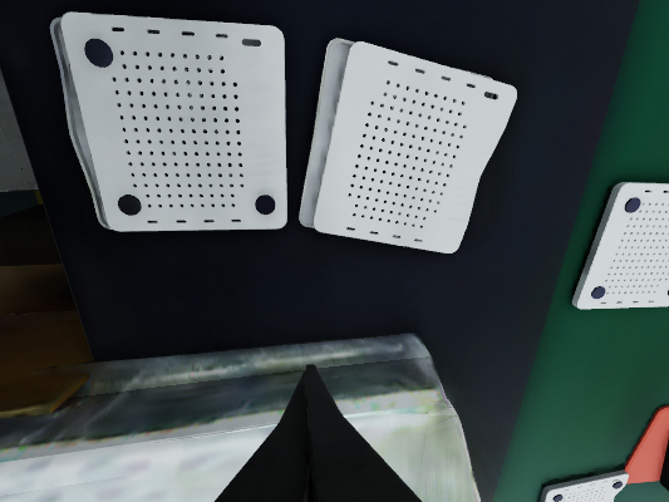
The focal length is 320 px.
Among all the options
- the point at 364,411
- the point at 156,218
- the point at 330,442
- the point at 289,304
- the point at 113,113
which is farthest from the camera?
the point at 289,304

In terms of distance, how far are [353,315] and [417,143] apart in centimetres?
12.6

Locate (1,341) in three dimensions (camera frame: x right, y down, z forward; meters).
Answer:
(-0.282, 0.077, 0.259)

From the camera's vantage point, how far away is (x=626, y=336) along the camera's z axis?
1.011 ft

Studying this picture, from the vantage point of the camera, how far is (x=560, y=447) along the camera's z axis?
1.161ft

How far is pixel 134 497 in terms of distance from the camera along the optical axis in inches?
7.09

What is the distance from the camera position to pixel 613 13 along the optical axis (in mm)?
191

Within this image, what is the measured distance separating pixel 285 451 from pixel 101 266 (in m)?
0.191

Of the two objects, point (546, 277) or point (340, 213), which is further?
point (546, 277)

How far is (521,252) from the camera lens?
0.241 m

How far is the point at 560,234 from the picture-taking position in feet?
0.789

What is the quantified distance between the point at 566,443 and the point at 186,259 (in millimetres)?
429

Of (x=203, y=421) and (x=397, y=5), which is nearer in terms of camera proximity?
(x=397, y=5)

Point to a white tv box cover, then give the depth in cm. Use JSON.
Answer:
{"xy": [480, 148], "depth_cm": 19.6}

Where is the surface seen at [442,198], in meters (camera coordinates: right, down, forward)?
(0.068, -0.033, 0.203)

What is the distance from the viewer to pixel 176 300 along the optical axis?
21.0 centimetres

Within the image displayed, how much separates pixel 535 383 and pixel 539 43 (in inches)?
11.22

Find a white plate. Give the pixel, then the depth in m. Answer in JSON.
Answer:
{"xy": [260, 154], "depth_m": 0.177}

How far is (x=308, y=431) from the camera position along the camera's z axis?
71 mm
